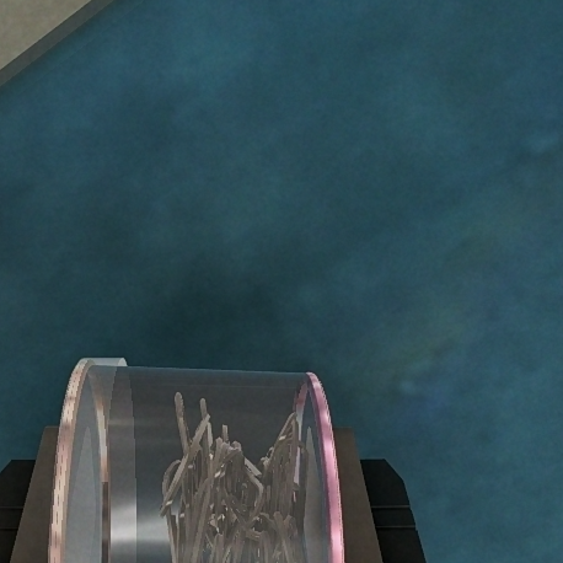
Aiming the tool tip at the point at (49, 137) without moving forward requires 2.4 cm left and 5.1 cm up.
Depth-wise, along the approach, the point at (49, 137) lies in front of the fingers by 2.6 cm.
To line the gripper up with the point at (232, 128), it should move 0.5 cm right and 5.2 cm up.
To be level with the point at (232, 128), the gripper must still advance 2.6 cm.
In the eye-in-hand camera, the up/down gap between the gripper's aim and the point at (169, 352) is 1.0 cm up.
Taken left-right from the claw, the point at (169, 352) is located 0.6 cm left.
The along-axis distance from the fingertips to the point at (169, 352) works out to 2.6 cm.
